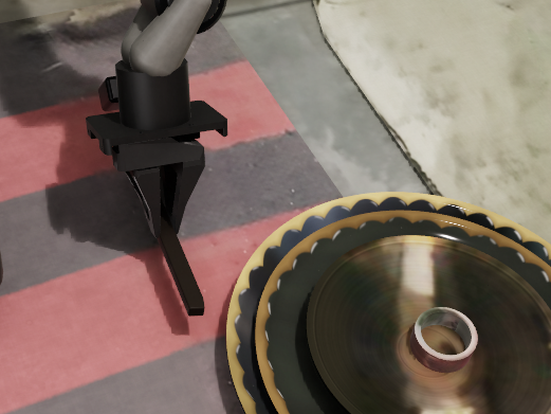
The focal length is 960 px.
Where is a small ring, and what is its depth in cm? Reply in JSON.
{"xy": [417, 341], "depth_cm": 78.1}
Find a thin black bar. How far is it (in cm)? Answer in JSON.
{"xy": [187, 292], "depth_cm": 77.1}
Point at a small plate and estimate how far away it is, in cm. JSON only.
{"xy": [524, 339], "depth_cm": 80.1}
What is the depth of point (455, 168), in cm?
96.2
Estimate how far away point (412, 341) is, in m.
0.79
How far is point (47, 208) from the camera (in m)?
0.87
